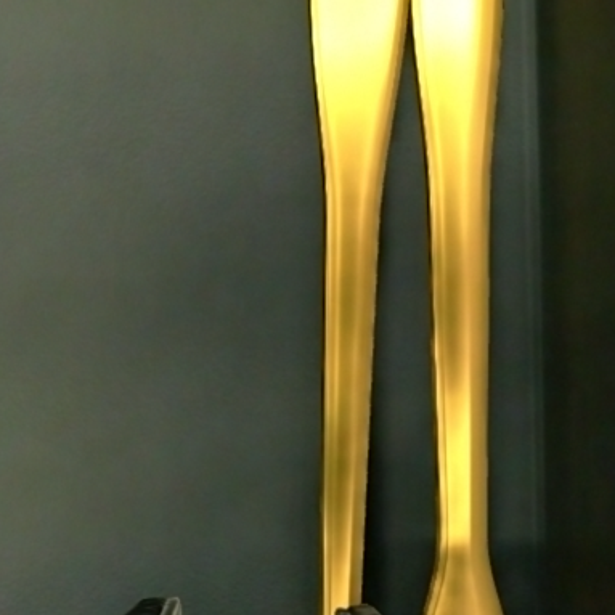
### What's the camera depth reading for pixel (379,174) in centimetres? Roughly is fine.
approx. 17 cm

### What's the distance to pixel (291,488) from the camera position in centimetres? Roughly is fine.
approx. 18 cm

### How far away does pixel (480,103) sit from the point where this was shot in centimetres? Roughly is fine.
approx. 17 cm

